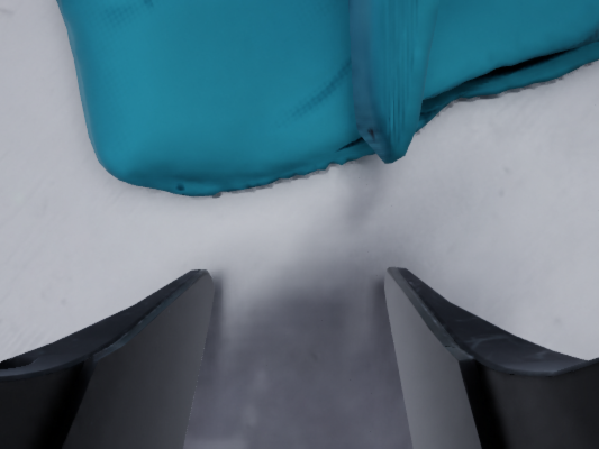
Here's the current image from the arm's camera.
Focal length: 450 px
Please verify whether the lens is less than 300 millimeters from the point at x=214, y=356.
yes
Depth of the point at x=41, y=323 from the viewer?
Estimated at 172 millimeters.
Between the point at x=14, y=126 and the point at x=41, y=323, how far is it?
It comes to 77 millimeters.
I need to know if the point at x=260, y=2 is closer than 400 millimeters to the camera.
yes
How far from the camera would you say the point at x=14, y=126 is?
It's about 173 millimeters away.
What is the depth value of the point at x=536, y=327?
I'd estimate 167 millimeters.
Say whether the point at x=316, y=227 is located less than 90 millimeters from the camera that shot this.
no
